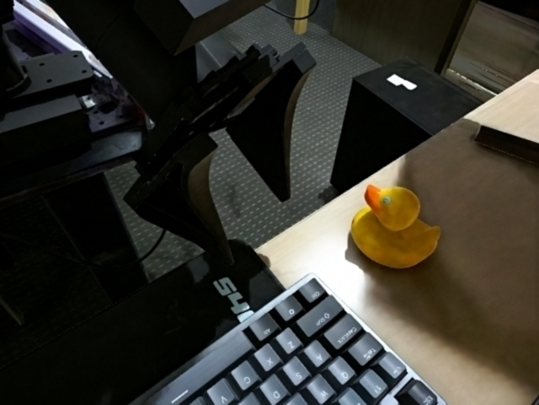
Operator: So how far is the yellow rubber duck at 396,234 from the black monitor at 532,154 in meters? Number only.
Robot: 0.224
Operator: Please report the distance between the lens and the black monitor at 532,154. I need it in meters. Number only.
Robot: 0.435
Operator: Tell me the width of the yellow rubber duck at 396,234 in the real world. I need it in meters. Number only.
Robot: 0.072
